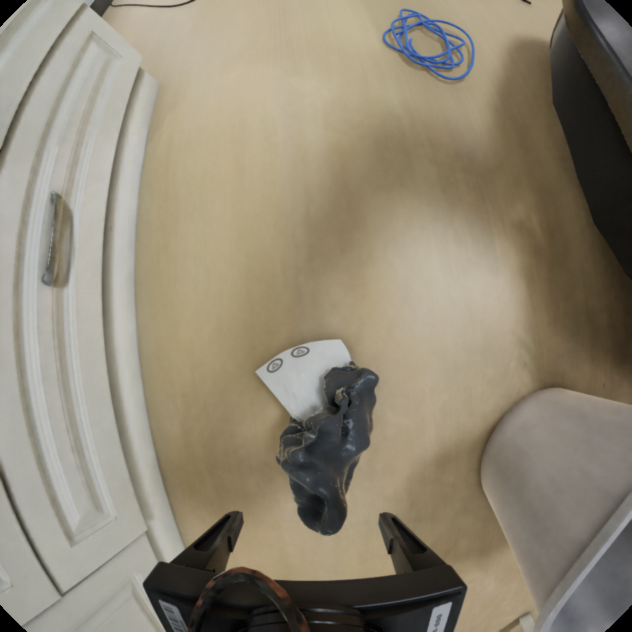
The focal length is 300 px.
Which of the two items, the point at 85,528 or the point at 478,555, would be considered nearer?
the point at 85,528

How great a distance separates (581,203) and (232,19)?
0.755m

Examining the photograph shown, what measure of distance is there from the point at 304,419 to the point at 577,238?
1.390 ft

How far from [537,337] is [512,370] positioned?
5.3cm

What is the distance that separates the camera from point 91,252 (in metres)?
0.292

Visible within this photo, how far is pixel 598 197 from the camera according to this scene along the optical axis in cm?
20.4

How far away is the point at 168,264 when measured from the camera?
0.387 m

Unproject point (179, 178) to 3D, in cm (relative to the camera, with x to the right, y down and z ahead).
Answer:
(-21.2, -21.4, 38.9)

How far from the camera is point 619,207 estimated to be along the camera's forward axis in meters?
0.175

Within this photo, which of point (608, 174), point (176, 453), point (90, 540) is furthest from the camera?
point (176, 453)

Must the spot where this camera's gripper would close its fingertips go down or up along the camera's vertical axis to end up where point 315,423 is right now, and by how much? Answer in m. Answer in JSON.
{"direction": "up", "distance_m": 0.044}

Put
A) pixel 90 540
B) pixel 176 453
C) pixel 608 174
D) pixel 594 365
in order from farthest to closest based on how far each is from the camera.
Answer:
pixel 176 453 → pixel 594 365 → pixel 90 540 → pixel 608 174

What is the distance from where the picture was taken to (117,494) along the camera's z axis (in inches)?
10.68

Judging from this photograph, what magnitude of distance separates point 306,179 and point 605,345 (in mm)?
479

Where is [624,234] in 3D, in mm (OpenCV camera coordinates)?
(340, -90, 188)

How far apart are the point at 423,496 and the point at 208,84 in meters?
0.730

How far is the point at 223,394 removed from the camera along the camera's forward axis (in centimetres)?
36.6

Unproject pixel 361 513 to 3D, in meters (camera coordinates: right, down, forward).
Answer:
(0.060, 0.262, 0.329)

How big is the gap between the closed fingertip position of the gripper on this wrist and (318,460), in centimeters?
5.7

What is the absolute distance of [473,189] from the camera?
312mm

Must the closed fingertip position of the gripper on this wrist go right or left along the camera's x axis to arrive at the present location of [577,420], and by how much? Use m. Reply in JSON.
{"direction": "right", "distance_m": 0.238}

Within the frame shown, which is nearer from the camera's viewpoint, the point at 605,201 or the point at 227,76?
the point at 605,201

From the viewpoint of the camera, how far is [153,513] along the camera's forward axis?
34.4 centimetres

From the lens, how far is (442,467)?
0.313 metres

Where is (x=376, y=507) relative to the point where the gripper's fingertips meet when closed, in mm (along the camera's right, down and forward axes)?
(83, 127, 178)

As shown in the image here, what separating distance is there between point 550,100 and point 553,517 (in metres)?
0.566

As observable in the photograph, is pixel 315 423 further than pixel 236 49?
No
